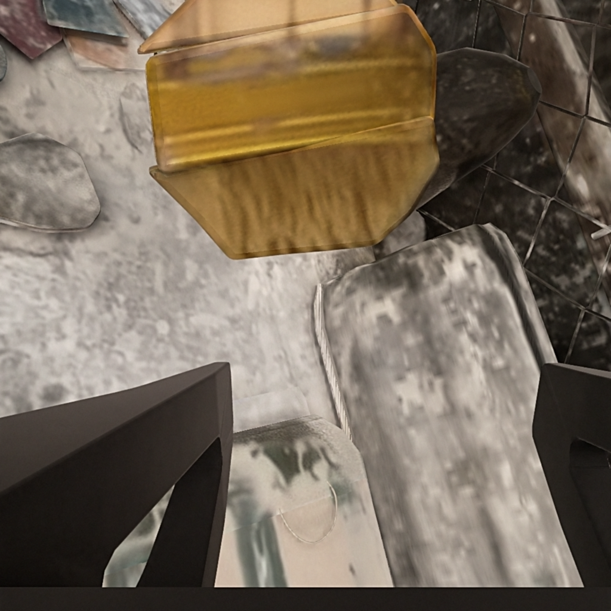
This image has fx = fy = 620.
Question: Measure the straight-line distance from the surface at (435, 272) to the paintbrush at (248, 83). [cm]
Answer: roughly 22.2 cm

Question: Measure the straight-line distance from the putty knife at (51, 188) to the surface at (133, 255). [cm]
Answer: roughly 5.8 cm

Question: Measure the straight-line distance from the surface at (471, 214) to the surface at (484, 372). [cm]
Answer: roughly 42.8 cm

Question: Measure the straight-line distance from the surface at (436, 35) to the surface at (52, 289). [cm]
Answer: roughly 65.6 cm

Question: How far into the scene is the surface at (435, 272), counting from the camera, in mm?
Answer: Depth: 392 mm.

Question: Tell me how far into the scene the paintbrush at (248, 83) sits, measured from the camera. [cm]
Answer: About 20.0 cm.

